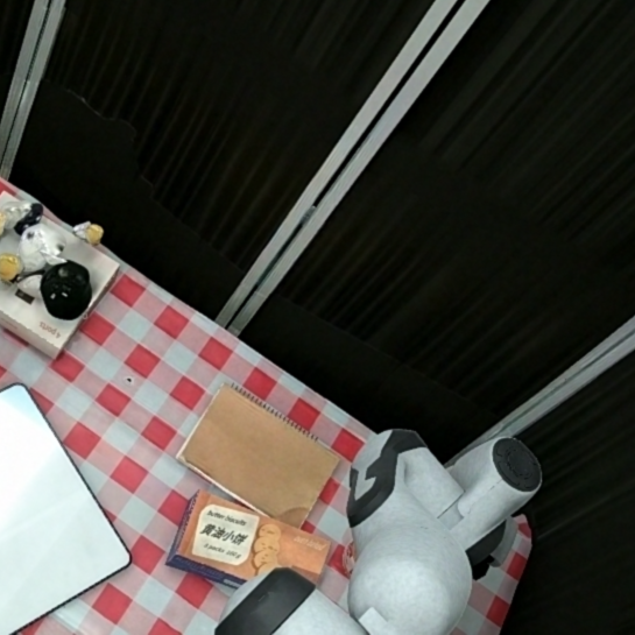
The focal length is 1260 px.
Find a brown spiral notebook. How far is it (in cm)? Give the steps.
Pixel: (295, 468)
Edges: (200, 418), (319, 494)
Size in pixels = √((319 - 200)² + (494 - 418)²) = 141 px
True size ≈ 20.8 cm
Depth = focal length · true size / size in pixels = 1260 · 20.8 / 141 = 185.9 cm
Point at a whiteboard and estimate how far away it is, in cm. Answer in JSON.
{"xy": [44, 536], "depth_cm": 167.6}
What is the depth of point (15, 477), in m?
1.700
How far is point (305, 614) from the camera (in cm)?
106.0
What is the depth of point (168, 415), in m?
1.831
